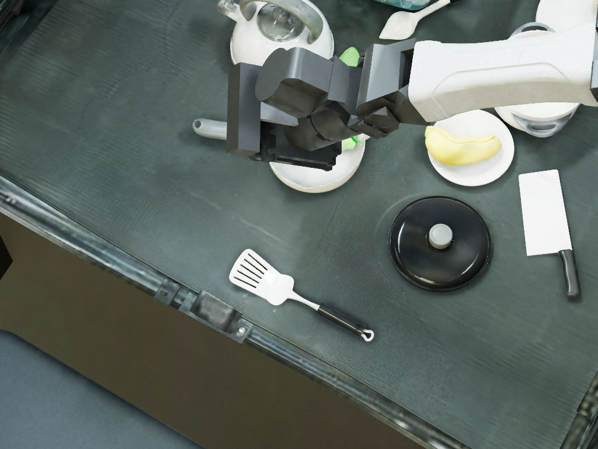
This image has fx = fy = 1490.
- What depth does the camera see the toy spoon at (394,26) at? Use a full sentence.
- The scene depth at the toy spoon at (394,26) is 1.81 m.
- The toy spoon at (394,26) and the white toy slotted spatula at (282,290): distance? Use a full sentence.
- In the real scene, the toy spoon at (394,26) and the white toy slotted spatula at (282,290) are separated by 0.37 m, point to point.
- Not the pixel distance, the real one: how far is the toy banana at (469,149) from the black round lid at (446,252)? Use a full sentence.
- A straight line from the toy banana at (469,149) to the black round lid at (446,252) would be 0.13 m long.
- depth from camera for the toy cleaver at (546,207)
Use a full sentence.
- From where the picture was taken, the toy cleaver at (546,207) is about 1.72 m away.
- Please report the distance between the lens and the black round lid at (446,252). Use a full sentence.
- The estimated depth of the black round lid at (446,252) from the camera is 1.68 m.
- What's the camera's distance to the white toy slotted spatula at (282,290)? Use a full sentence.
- The range from the camera to the white toy slotted spatula at (282,290) is 1.68 m.
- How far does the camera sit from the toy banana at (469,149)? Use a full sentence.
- The scene depth at the toy banana at (469,149) is 1.71 m.
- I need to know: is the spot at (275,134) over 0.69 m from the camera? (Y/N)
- Y
